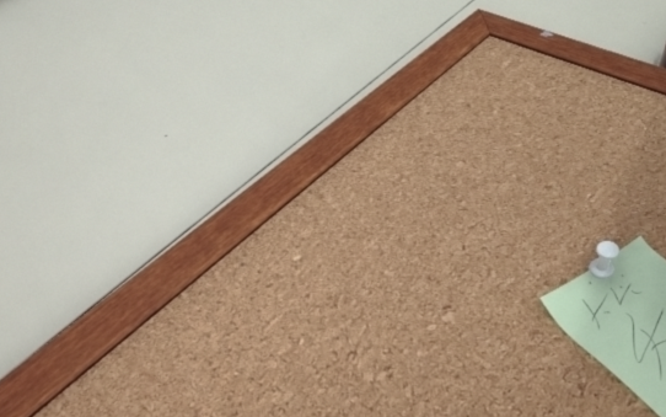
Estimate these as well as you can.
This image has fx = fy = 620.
<question>Give me the range from the camera to point (544, 186). Use m.</question>
<answer>About 0.245 m</answer>
<question>Give me the range from the camera to point (646, 349). Use m.</question>
<answer>About 0.187 m</answer>
<question>Give me the range from the camera to point (430, 11). Use m.</question>
<answer>About 0.377 m</answer>
<question>Give me the range from the camera to point (350, 81). Use m.</question>
<answer>About 0.330 m</answer>
